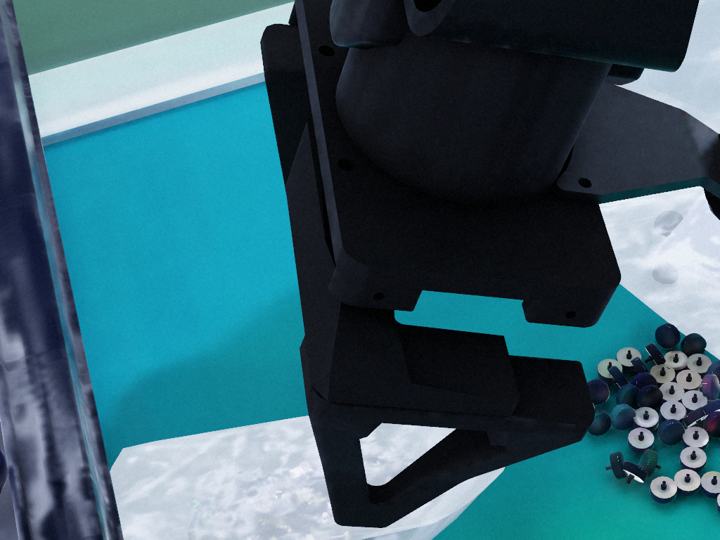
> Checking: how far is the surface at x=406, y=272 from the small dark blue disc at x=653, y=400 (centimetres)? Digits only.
21.3
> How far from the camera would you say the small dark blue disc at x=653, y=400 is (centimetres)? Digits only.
52.9
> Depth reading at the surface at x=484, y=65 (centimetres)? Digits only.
33.3
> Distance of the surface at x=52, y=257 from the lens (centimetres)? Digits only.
50.8
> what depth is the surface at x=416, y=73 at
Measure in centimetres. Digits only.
34.1
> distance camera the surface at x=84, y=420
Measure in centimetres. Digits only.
46.4
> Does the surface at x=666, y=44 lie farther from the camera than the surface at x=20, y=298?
no
